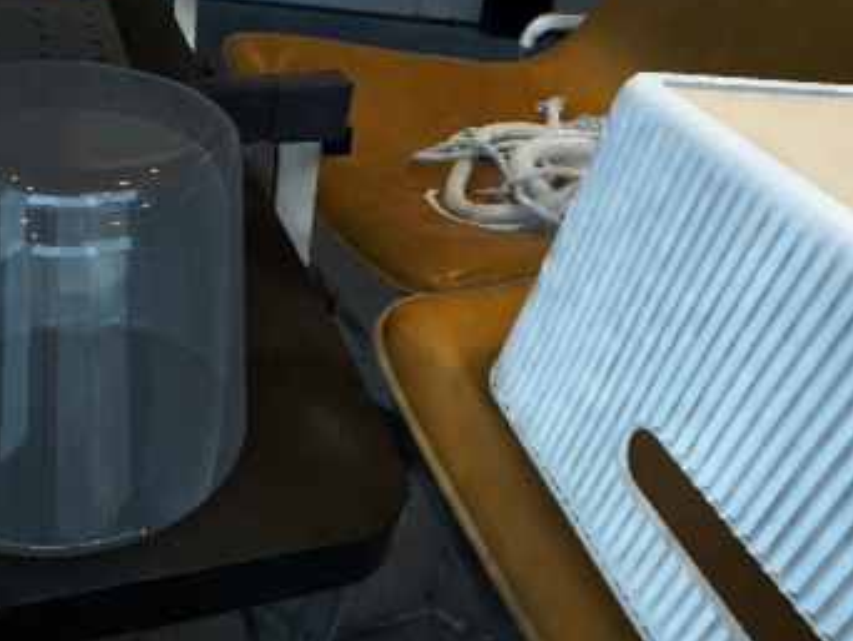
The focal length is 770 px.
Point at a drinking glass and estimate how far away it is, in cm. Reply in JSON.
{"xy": [103, 293], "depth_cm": 13.0}
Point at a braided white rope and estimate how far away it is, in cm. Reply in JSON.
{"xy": [512, 218], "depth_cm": 51.0}
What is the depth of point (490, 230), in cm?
50.2
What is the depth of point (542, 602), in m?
0.31
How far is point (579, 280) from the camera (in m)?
0.30
